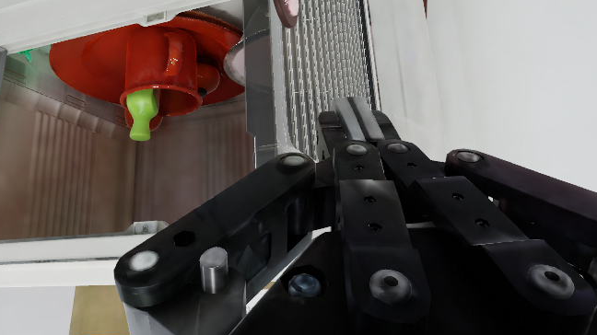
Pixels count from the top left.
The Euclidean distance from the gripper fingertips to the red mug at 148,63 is 0.35 meters.
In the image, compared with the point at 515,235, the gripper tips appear higher.
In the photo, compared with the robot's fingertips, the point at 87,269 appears lower.
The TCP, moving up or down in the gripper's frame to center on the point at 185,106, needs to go 0.14 meters down.
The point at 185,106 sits 0.39 meters from the gripper's fingertips.
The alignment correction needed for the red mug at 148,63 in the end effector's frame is 0.14 meters left and 0.07 meters down.
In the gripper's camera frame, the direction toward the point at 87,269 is down.
